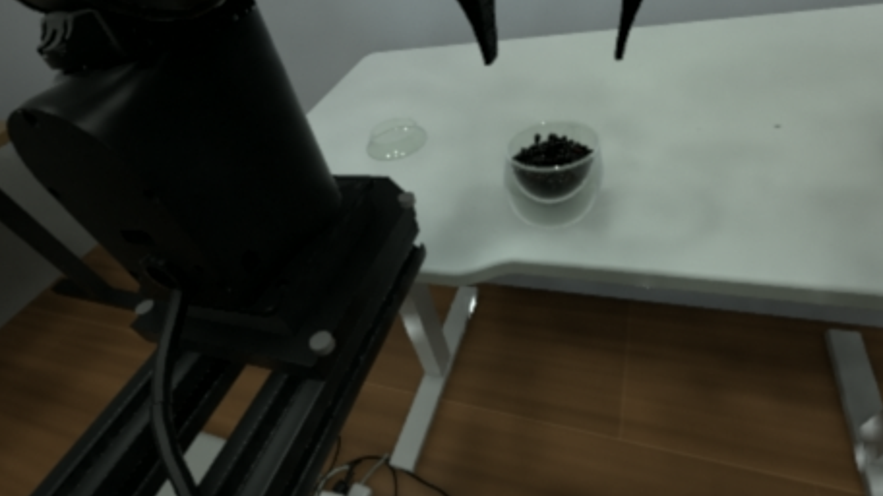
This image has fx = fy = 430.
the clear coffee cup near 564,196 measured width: 4 inches
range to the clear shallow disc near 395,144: 23 inches
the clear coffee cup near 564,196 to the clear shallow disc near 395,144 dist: 11 inches
